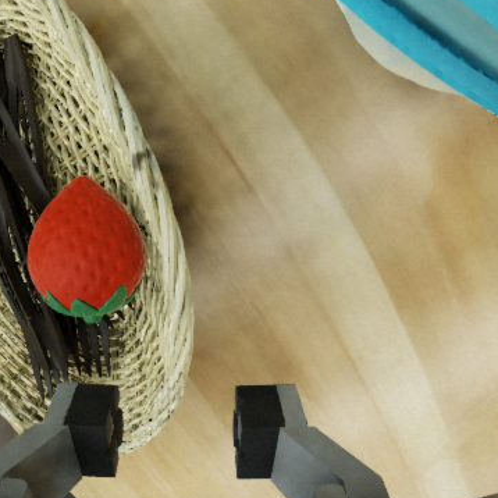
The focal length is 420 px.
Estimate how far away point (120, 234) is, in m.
0.141
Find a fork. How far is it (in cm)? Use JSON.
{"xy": [22, 316], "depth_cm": 18.1}
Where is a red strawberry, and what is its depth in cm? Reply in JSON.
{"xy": [89, 259], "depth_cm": 13.5}
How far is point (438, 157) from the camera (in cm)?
12.7
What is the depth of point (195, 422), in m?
0.221
